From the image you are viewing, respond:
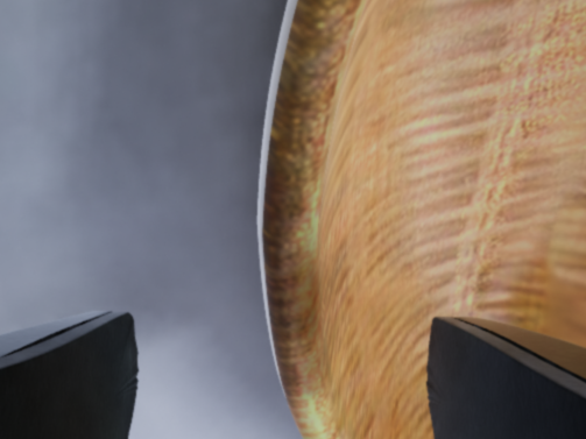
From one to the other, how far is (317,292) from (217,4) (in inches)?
1.73

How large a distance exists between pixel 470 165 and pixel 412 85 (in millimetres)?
28

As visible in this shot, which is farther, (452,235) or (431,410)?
(452,235)

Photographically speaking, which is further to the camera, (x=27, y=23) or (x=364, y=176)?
(x=364, y=176)

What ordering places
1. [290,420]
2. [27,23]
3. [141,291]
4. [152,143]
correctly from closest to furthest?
[27,23], [152,143], [141,291], [290,420]

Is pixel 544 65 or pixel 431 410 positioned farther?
pixel 544 65

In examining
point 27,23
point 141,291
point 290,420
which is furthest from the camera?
point 290,420

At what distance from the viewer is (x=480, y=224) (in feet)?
0.562

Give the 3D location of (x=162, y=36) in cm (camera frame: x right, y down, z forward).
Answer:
(-1.9, -2.6, 12.6)

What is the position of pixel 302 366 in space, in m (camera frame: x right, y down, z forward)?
(0.001, 0.021, 0.127)

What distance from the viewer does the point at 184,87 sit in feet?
0.436

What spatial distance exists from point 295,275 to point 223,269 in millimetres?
52

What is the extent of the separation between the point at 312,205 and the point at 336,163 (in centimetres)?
1.7

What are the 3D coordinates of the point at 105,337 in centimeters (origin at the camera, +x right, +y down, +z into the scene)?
(-2.2, 1.4, 10.2)

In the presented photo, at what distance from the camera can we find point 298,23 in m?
0.089

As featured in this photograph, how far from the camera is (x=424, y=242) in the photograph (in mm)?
165

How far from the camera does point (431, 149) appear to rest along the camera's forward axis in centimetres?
15.2

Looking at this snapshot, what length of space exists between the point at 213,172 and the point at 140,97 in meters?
0.021

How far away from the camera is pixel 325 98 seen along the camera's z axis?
95mm

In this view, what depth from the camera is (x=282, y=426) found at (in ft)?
0.679

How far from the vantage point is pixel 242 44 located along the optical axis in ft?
0.433

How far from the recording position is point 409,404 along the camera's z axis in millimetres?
174
